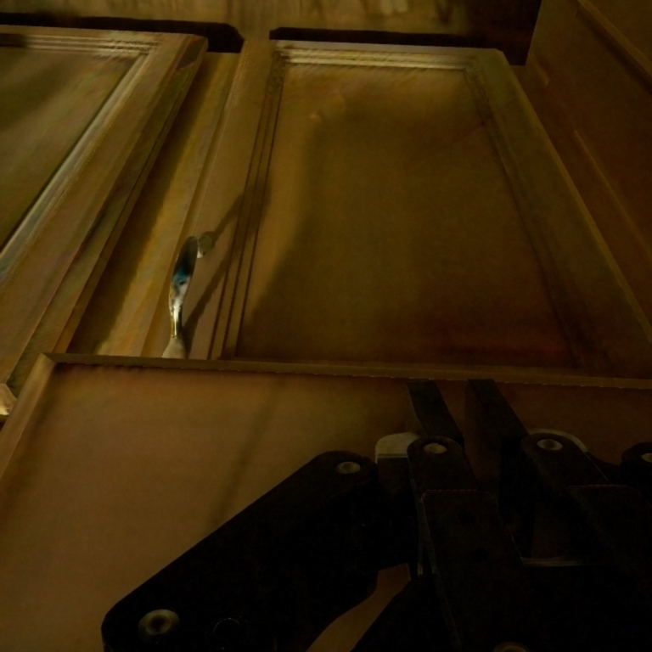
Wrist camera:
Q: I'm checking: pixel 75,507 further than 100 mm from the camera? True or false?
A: True
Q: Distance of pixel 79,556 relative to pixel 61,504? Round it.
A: Around 2 cm
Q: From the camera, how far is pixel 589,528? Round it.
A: Around 9 cm
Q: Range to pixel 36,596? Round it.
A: Around 15 cm
